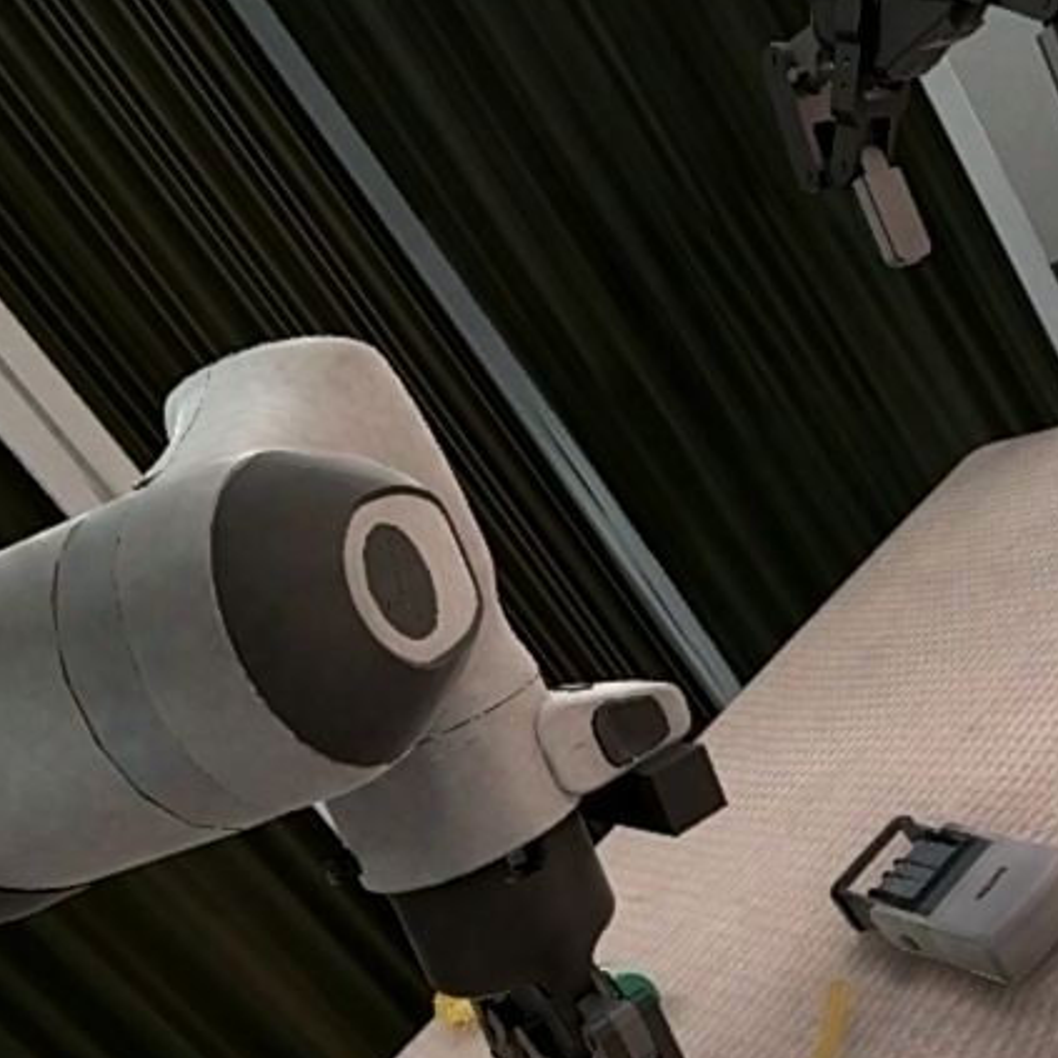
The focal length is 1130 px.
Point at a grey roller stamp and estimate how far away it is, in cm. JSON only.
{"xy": [1009, 911], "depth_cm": 46.4}
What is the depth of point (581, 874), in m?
0.40
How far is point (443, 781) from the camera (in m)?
0.36
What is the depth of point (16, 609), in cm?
27.7
